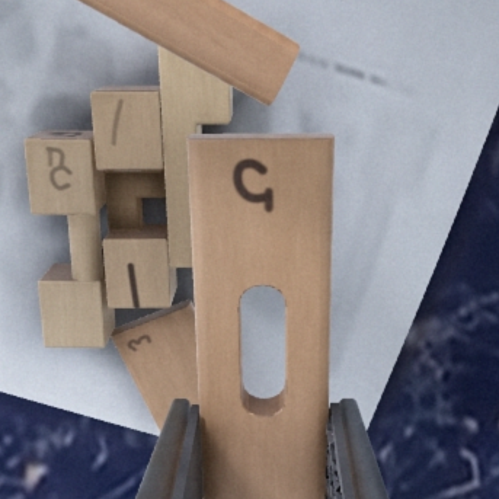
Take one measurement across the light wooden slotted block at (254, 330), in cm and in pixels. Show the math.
Real size ≈ 2.8 cm
Edge pixels: (196, 330), (330, 330)
Apparent size = 330 - 196 = 134 px
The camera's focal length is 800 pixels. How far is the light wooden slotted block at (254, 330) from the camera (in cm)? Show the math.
Distance = focal length · real size / apparent size = 800 · 2.8 / 134 = 16.7 cm
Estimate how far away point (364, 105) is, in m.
0.246
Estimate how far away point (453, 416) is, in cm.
28.8
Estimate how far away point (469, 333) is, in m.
0.276
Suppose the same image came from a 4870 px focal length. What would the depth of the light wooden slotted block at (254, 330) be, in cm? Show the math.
Distance = focal length · real size / apparent size = 4870 · 2.8 / 134 = 101.8 cm
